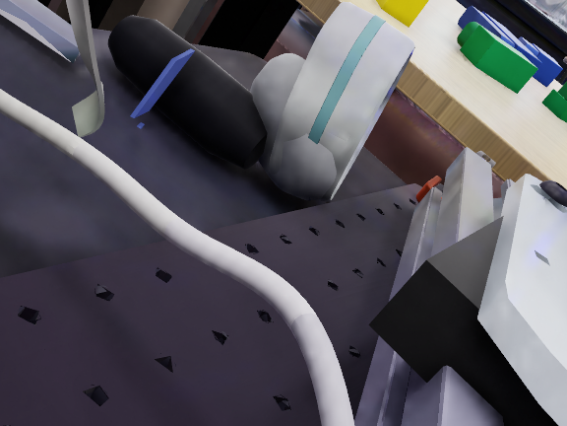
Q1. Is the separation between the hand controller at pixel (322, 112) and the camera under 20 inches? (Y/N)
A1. Y

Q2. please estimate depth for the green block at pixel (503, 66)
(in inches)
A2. 28.5

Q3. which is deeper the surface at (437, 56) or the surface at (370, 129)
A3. surface at (437, 56)

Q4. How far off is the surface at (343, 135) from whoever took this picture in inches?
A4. 12.1

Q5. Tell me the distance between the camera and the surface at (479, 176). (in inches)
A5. 13.9

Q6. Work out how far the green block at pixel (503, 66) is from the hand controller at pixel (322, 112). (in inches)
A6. 18.6

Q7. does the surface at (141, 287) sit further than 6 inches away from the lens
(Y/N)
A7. Y

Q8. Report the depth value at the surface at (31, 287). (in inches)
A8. 7.1

